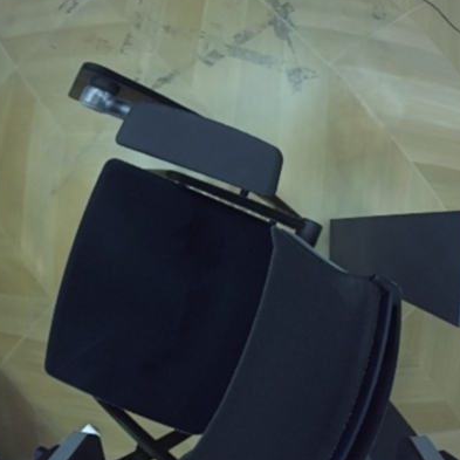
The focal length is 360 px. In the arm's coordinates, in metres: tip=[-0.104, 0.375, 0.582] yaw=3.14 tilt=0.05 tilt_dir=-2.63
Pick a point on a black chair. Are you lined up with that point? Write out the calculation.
Black chair: pixel (287, 433)
Spot straight below the gripper: (247, 264)
Error right in the image ≈ 0.042 m
Error up in the image ≈ -0.166 m
Image right, in the arm's axes = (cos(yaw), sin(yaw)) = (cos(3.14), sin(3.14)) = (-1.000, 0.002)
Image up, in the arm's axes = (-sin(yaw), cos(yaw)) = (-0.002, -1.000)
Move = error right × image right + error up × image up = 0.042 × (-1.000, 0.002) + (-0.166) × (-0.002, -1.000) = (-0.042, 0.166) m
Target = tip + move = (-0.104, 0.375) + (-0.042, 0.166) = (-0.146, 0.541) m
Distance to move = √((-0.042)² + 0.166²) = 0.171 m
Lined up (within 0.02 m)? 0.171 ≥ 0.02, so no
